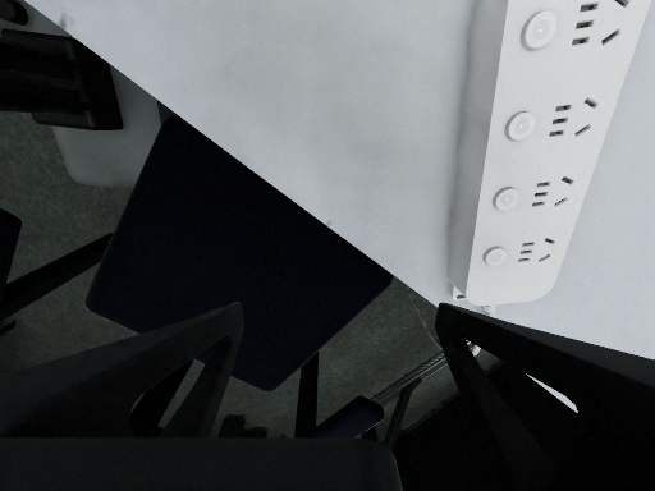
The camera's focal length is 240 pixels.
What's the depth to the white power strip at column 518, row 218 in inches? 6.4
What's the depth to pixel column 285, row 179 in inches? 7.1
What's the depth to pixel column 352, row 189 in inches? 7.2
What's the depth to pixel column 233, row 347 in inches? 4.0
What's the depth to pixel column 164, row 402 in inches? 22.1
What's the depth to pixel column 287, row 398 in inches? 54.4
